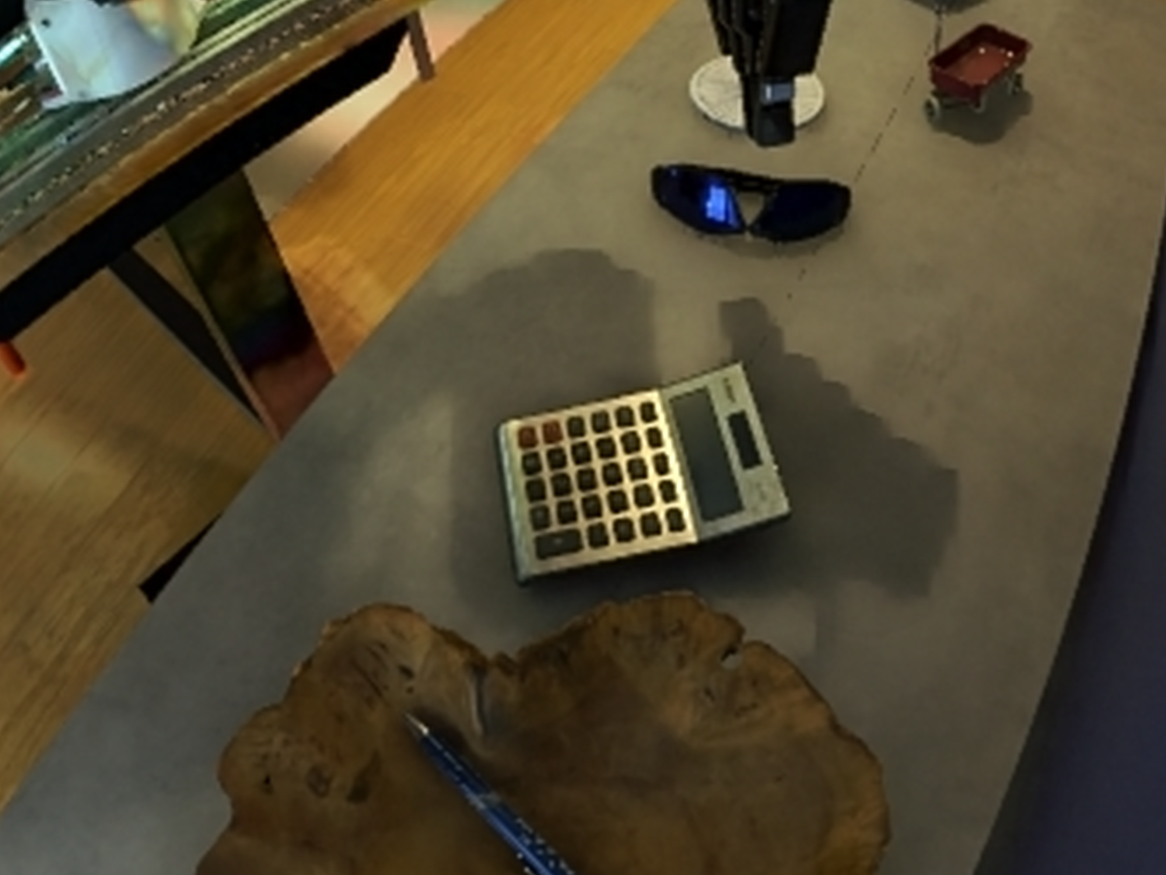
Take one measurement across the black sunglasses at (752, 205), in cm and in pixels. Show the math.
Actual size ≈ 13.2 cm
Endpoints: (651, 194), (846, 216)
Size in the image = √((846 - 651)² + (216 - 194)²) = 196 px
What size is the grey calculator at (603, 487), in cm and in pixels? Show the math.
Actual size ≈ 14.4 cm
Endpoints: (505, 513), (769, 445)
Size in the image = √((769 - 505)² + (513 - 445)²) = 273 px
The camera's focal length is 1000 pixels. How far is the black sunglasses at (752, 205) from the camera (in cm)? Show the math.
Depth = focal length × actual size / size in the image = 1000 × 13.2 / 196 = 67.3 cm
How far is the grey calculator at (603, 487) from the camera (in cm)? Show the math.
Depth = focal length × actual size / size in the image = 1000 × 14.4 / 273 = 52.7 cm
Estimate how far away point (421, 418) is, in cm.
58.1
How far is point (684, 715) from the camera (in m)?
0.435
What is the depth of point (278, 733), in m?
0.430
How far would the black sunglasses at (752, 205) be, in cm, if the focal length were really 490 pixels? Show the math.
Depth = focal length × actual size / size in the image = 490 × 13.2 / 196 = 33.0 cm
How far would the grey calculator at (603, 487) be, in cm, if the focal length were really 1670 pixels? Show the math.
Depth = focal length × actual size / size in the image = 1670 × 14.4 / 273 = 88.1 cm
